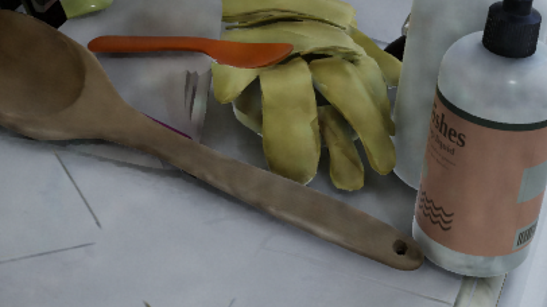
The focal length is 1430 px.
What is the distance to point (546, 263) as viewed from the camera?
3.128 ft

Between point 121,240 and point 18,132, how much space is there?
10.9 centimetres

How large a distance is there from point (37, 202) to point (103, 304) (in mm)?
90

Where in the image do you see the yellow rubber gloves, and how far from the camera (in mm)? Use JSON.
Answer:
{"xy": [330, 84], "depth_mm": 817}

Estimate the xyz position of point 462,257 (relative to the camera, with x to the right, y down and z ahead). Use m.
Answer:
(0.101, 0.056, 0.757)

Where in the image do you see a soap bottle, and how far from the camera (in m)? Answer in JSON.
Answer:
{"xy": [476, 167], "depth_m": 0.726}

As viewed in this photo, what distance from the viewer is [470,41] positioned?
2.383 ft

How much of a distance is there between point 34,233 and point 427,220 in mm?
209

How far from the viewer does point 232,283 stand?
742 millimetres

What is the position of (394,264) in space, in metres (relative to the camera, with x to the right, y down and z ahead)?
(0.065, 0.060, 0.767)

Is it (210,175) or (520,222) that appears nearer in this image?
(520,222)

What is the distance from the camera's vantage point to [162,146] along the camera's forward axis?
2.651 ft

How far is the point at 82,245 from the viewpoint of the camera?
753 millimetres

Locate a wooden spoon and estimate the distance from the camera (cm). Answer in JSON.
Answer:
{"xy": [37, 73], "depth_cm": 84.5}

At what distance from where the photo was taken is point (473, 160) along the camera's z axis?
2.376 feet

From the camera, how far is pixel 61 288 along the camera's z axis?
0.722 m

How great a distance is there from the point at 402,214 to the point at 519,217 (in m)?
0.085

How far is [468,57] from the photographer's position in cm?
71.6
